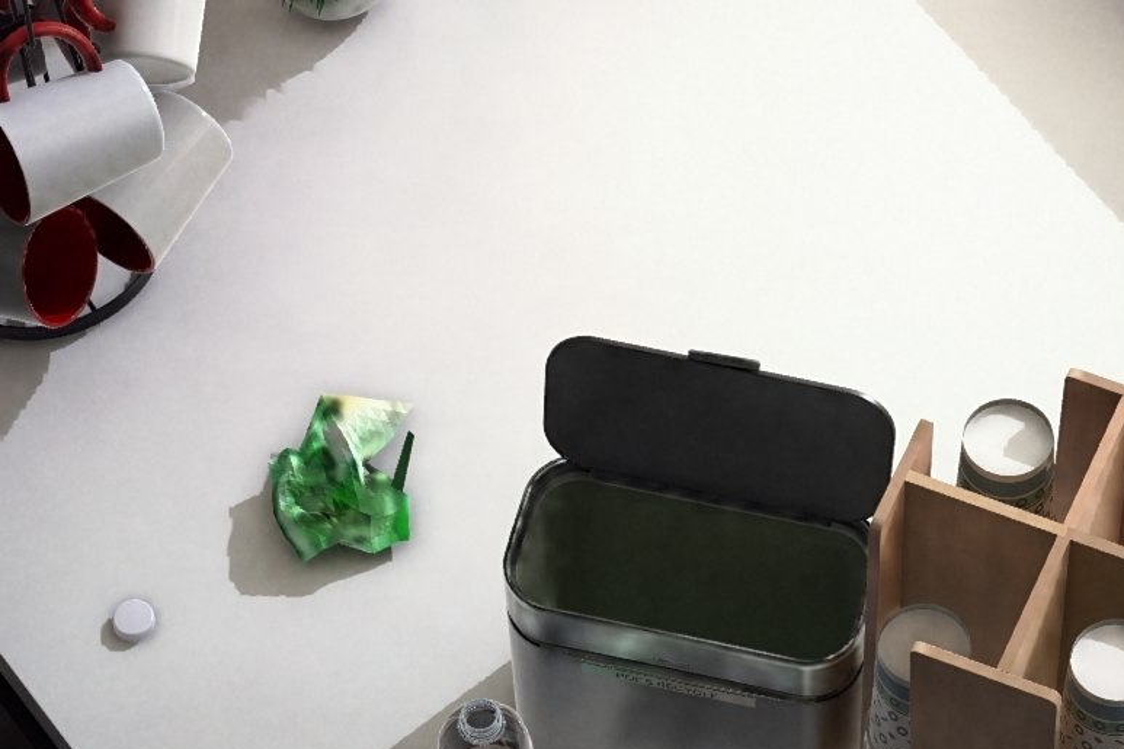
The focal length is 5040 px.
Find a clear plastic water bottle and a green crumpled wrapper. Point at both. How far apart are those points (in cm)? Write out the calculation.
Clear plastic water bottle: pixel (476, 742), depth ~ 331.4 cm
Green crumpled wrapper: pixel (364, 506), depth ~ 357.2 cm
Difference across the image ~ 17.9 cm
Depth difference = 357.2 - 331.4 = 25.8 cm
Straight-line distance = sqrt(difference across the image**2 + depth difference**2) = sqrt(17.9**2 + 25.8**2) = 31.4 cm
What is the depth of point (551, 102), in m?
3.803
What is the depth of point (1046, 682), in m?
3.175
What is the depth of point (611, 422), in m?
3.347
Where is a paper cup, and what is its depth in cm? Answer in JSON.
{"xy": [1102, 733], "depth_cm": 306.6}
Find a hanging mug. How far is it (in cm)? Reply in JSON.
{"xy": [60, 153], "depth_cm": 343.1}
